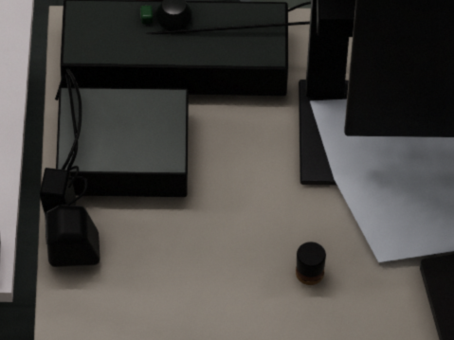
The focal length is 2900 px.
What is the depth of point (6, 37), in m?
3.90
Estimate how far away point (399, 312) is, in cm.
366.9
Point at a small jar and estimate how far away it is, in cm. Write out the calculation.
Location: (313, 271)
Edge pixels: (309, 285), (312, 241)
Size in pixels = √((312 − 309)² + (285 − 241)²) = 44 px
True size ≈ 5.9 cm
Distance from the camera = focal length × true size / size in pixels = 2900 × 5.9 / 44 = 388.9 cm
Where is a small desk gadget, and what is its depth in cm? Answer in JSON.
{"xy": [64, 235], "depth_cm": 366.8}
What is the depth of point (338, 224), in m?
3.75
